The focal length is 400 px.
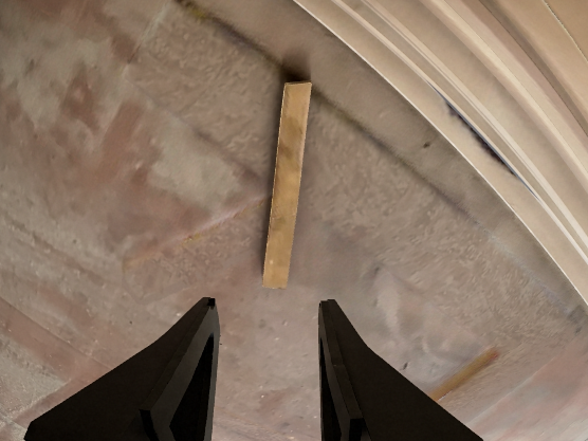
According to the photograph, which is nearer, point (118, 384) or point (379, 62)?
point (118, 384)

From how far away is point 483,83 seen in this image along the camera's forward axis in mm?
106

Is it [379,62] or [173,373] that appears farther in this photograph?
[379,62]

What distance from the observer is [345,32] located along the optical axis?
133 millimetres

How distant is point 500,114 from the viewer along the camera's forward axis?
0.110m

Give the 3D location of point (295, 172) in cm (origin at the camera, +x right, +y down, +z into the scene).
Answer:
(0.1, -2.0, 17.0)

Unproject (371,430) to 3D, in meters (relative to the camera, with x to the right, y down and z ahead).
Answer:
(0.014, 0.039, 0.067)

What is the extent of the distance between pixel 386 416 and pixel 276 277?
5.01 inches

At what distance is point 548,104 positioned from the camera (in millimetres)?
82

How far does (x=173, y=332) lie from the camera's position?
0.106 metres

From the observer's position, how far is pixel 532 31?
61 millimetres

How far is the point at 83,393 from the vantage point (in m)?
0.073

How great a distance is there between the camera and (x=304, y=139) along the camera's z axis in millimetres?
163

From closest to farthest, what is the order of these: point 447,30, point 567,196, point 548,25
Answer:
1. point 548,25
2. point 447,30
3. point 567,196

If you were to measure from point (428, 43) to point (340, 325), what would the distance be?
0.274 feet

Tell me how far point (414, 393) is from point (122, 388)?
62mm

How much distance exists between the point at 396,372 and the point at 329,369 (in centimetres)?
1.8
